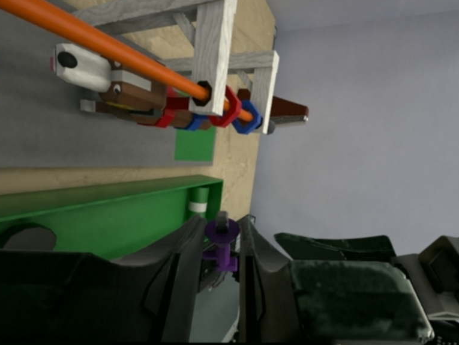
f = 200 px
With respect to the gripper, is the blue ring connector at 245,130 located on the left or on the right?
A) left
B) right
B
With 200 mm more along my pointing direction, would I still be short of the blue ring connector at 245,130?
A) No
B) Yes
A
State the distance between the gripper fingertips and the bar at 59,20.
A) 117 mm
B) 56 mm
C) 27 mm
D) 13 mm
A
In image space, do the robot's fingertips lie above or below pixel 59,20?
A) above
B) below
B
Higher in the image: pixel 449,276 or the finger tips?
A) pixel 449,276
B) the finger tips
B
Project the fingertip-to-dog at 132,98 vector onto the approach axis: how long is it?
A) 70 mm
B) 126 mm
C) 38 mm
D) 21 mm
A
